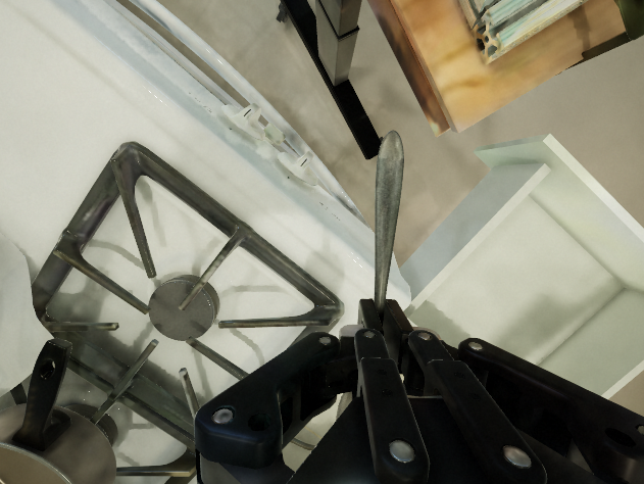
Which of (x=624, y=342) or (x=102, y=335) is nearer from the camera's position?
(x=102, y=335)

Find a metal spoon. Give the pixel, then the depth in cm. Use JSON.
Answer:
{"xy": [386, 229], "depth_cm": 15.3}

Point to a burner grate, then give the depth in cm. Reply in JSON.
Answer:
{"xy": [64, 256], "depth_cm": 26.9}

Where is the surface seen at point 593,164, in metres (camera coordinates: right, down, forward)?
(1.041, -0.295, 1.158)

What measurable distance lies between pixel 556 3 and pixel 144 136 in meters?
0.387

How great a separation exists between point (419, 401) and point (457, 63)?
34.0cm

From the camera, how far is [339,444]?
76 millimetres

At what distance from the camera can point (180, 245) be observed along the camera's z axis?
1.075 feet

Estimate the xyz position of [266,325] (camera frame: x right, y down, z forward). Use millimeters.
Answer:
(-52, 79, 285)

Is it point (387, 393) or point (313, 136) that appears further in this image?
point (313, 136)

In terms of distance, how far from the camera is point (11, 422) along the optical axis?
0.277 metres

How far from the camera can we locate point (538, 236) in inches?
18.37

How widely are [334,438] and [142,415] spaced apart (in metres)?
0.360

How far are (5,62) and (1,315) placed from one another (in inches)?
8.97

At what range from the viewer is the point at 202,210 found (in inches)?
11.14

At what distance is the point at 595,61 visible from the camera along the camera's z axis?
1.080 metres

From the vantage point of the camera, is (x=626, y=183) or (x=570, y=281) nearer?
(x=570, y=281)

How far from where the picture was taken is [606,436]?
0.078 m

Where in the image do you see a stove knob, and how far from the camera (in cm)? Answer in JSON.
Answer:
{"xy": [233, 113], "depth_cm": 31.1}

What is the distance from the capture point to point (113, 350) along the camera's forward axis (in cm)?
36.0
